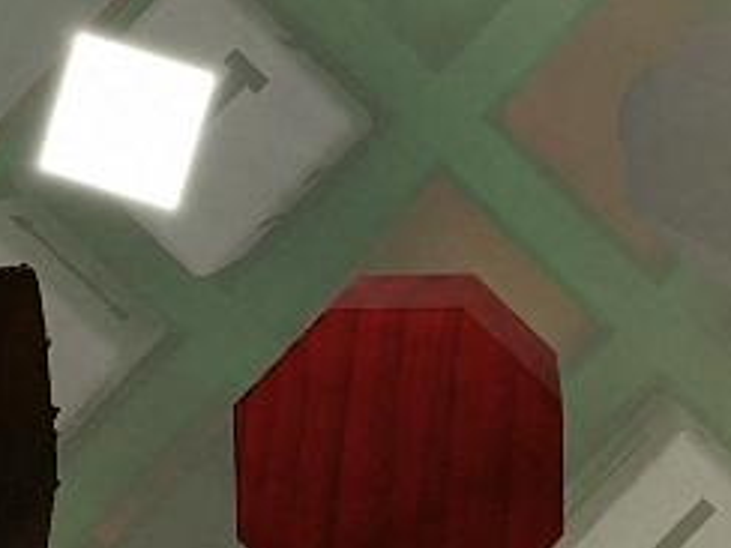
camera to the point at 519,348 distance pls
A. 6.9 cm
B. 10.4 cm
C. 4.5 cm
B. 10.4 cm
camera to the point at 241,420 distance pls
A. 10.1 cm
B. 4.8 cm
A. 10.1 cm
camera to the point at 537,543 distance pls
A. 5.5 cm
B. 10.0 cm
B. 10.0 cm
